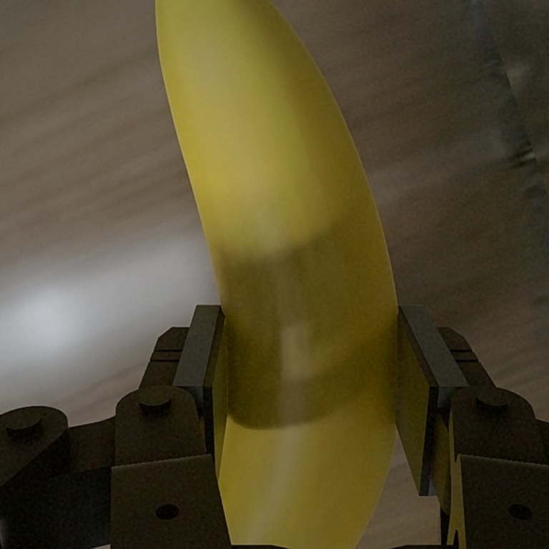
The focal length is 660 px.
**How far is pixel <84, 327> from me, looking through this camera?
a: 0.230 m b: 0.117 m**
a

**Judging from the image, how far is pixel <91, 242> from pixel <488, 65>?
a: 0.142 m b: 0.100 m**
a

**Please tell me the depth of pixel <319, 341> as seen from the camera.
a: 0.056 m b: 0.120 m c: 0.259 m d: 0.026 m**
b

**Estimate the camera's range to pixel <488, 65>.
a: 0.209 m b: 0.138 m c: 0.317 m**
a

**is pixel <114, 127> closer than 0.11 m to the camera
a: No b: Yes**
a

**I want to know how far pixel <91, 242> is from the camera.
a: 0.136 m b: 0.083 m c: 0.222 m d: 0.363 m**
c

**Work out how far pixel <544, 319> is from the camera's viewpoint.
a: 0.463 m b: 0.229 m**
b

